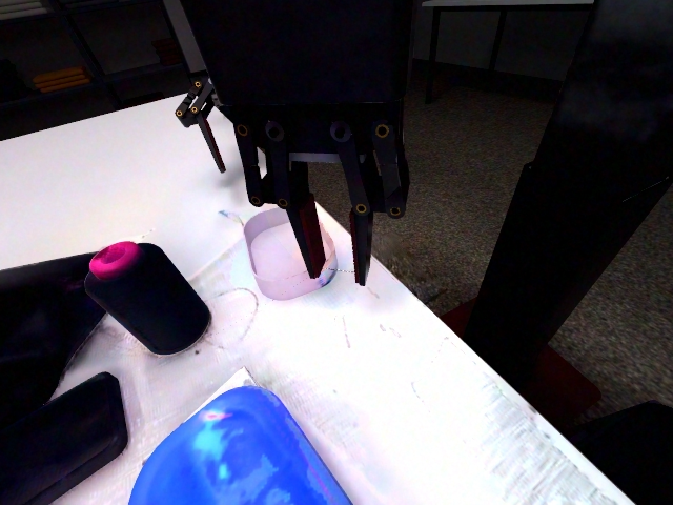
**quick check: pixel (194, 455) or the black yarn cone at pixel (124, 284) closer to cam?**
Pixel (194, 455)

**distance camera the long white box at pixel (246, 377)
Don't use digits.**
Two hundred four millimetres

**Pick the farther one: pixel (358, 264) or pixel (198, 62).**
Pixel (198, 62)

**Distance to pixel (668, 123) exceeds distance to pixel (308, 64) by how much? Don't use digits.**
Two hundred twenty-four millimetres

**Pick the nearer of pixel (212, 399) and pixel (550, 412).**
Pixel (212, 399)

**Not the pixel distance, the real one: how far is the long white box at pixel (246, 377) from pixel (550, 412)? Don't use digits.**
One thousand fifty-two millimetres

